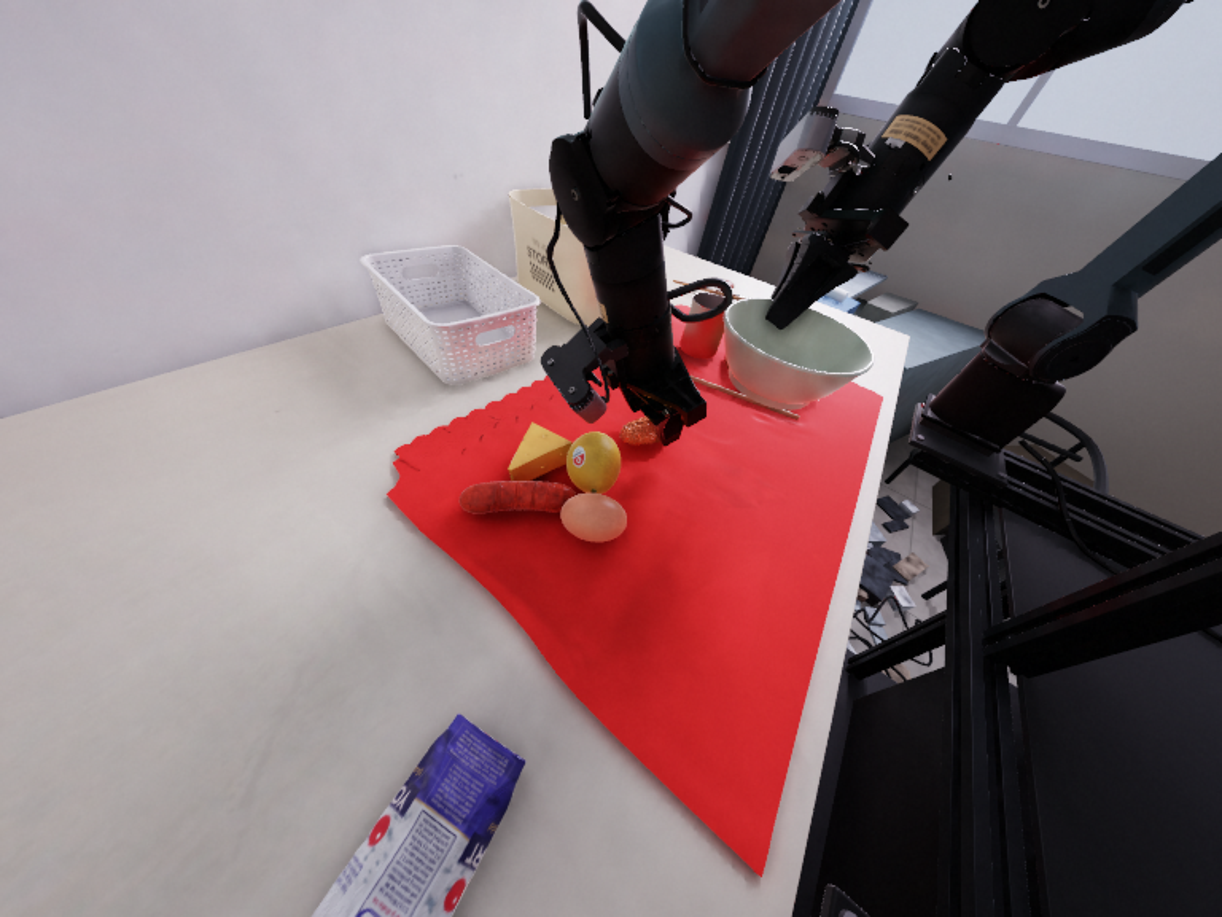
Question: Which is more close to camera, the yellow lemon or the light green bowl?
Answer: the light green bowl

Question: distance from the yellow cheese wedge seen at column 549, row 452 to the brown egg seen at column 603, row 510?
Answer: 90 millimeters

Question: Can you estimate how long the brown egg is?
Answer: 56 millimeters

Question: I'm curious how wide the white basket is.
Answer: 193 millimeters

